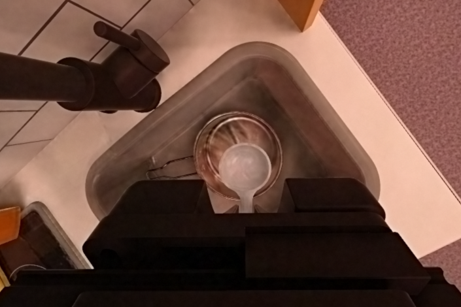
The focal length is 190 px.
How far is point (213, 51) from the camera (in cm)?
16.7
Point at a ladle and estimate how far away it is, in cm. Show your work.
Position in the image: (246, 177)
Opposite edges: (219, 164), (263, 186)
Apparent span = √((263 − 219)² + (186 − 164)²) = 49 px
Physical span ≈ 3.9 cm
Distance = focal length × physical span ÷ apparent span = 190 × 3.9 ÷ 49 = 15.1 cm
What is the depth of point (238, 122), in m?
0.234
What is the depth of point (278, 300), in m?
0.027
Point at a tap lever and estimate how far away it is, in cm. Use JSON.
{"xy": [138, 42], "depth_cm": 11.9}
